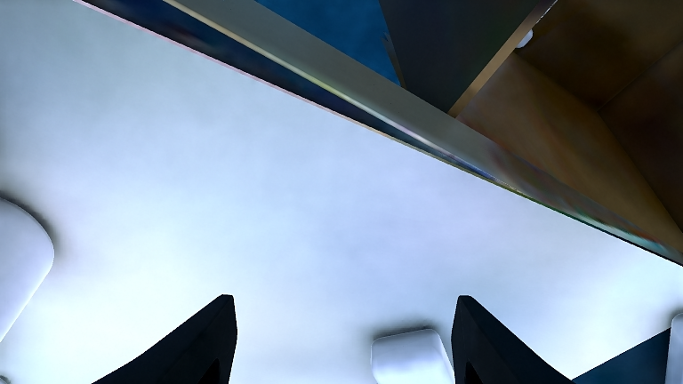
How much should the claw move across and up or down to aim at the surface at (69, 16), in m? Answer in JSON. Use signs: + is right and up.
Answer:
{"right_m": -0.090, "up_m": 0.058}
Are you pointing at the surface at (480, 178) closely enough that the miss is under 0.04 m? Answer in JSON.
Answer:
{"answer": false}
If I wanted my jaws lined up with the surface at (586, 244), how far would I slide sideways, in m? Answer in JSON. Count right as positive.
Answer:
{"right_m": 0.110}
